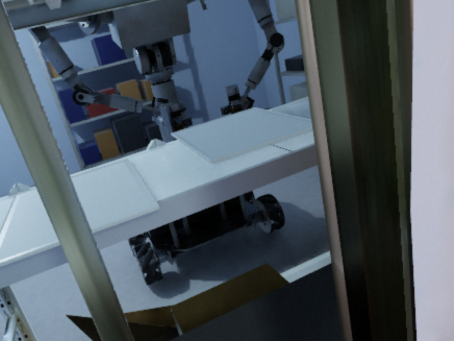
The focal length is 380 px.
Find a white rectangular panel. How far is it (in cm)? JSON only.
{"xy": [220, 132], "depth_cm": 105.8}
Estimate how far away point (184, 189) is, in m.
0.734
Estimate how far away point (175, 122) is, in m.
1.295
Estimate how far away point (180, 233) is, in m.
1.776
